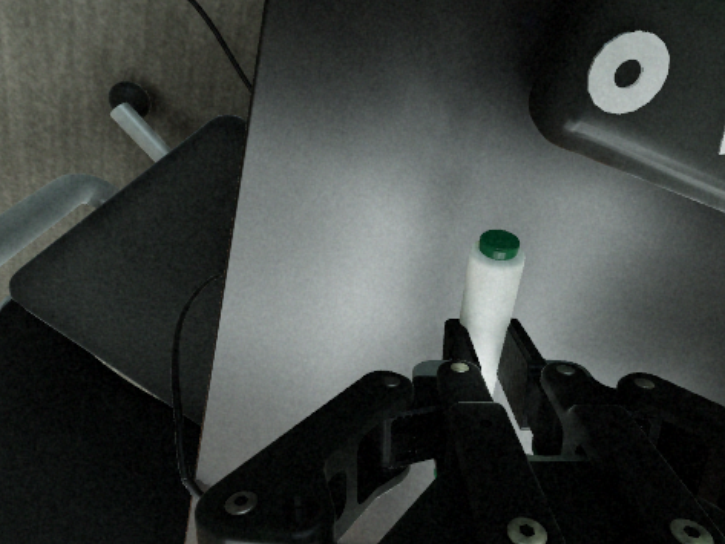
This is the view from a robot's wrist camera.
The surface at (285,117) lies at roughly 0.18 metres from the camera.
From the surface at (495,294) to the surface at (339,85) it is 0.09 metres.
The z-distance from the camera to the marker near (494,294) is 0.14 metres.
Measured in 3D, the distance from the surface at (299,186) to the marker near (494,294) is 0.09 metres.
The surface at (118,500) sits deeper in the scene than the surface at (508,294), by 0.61 metres.
